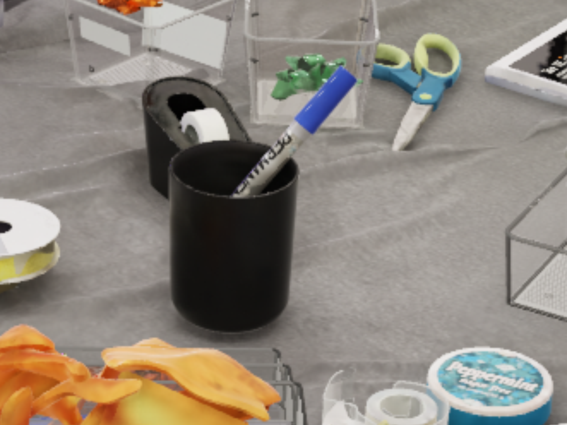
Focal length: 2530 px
### How far into the scene is pixel (461, 302), counting from the camera? (in feet) A rough figure will do. Answer in JSON.
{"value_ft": 6}

### Given pixel (449, 88) and the white ribbon spool at (24, 233), return the one farther from the camera. Answer in JSON.
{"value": "pixel (449, 88)"}

### Tell me the distance from the camera to pixel (537, 415). (in feet) A rough figure will do. Answer in JSON.
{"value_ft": 5}

### Distance from camera: which is greater, the black mug at (228, 244) or pixel (459, 165)? Answer in JSON.
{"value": "pixel (459, 165)"}

### From where this photo was taken, how far away is pixel (110, 266)? (in feet) A rough figure will do. Answer in JSON.
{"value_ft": 6}

### between pixel (415, 424) and pixel (473, 50) which is further from camera
Answer in JSON.
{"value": "pixel (473, 50)"}

### How far does the white ribbon spool at (24, 233) sit from pixel (461, 302)? (in feet) A rough figure will do. Answer in JSON.
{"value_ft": 1}

